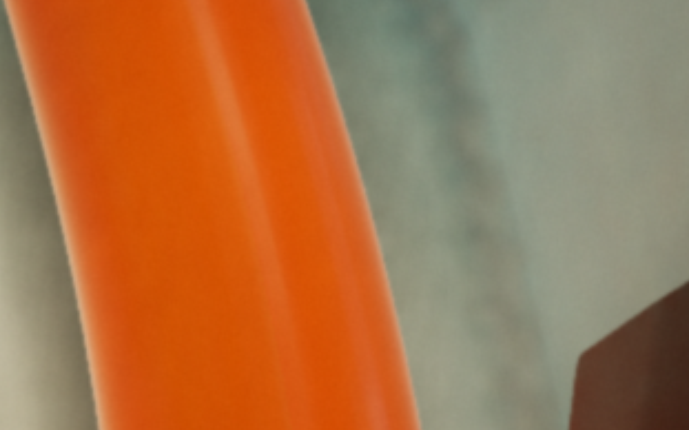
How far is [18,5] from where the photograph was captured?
110 millimetres

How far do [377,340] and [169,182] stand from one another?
21mm

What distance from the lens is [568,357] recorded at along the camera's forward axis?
0.404ft

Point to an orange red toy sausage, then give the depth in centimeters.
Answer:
(235, 171), 10.0 centimeters

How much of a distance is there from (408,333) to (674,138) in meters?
0.037

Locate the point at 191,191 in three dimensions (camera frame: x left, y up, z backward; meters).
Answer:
(0.012, 0.002, -0.100)

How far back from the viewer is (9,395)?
11.8 cm

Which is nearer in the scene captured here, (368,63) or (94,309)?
(94,309)

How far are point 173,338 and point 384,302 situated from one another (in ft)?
0.060

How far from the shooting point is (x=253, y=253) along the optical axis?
0.099m

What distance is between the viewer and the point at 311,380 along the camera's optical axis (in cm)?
9.7

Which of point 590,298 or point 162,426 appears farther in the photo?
point 590,298

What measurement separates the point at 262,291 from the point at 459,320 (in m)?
0.038

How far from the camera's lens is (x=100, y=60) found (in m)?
0.104

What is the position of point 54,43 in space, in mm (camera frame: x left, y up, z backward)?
(25, 15, -106)

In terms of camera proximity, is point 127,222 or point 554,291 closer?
point 127,222

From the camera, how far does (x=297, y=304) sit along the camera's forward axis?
9.9 centimetres

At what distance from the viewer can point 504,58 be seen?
130 millimetres
